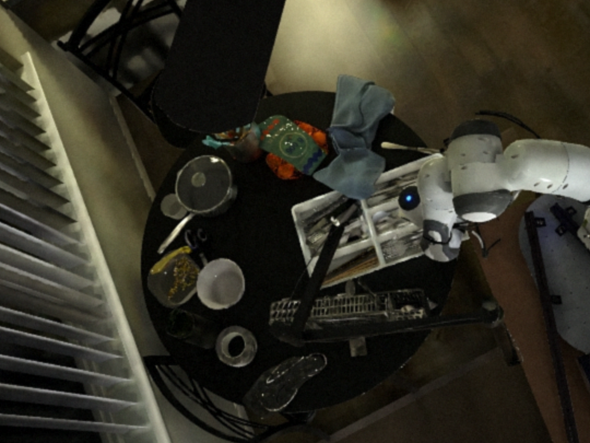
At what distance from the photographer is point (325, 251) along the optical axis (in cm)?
157.3

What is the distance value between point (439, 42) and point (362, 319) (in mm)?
1599

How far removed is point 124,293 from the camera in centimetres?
261.6

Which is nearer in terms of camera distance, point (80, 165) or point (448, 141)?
point (448, 141)

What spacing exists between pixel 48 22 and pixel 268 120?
1.216 meters

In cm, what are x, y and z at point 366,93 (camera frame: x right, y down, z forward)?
(23.4, -41.8, 253.2)

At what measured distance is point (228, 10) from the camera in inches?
43.16

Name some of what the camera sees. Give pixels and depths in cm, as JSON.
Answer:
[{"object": "clear plastic container", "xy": [166, 286], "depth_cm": 257.5}, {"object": "light blue towel", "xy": [375, 101], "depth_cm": 251.1}, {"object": "chair", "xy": [169, 130], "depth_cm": 307.4}]

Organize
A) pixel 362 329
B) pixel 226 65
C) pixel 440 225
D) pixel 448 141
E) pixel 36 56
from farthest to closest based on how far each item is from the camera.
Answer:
pixel 36 56 > pixel 440 225 > pixel 448 141 > pixel 362 329 > pixel 226 65

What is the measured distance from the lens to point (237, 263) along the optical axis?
2.524 m

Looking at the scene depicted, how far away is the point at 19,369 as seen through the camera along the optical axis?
1.934 metres

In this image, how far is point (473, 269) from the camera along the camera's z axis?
3029 millimetres

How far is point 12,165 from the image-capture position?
2441 mm

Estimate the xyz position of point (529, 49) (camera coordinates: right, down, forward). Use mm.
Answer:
(969, -710, 3223)

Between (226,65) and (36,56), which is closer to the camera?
(226,65)

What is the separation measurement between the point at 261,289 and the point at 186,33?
1.460 metres

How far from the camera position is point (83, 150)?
2.985 metres

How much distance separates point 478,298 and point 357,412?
0.638 metres
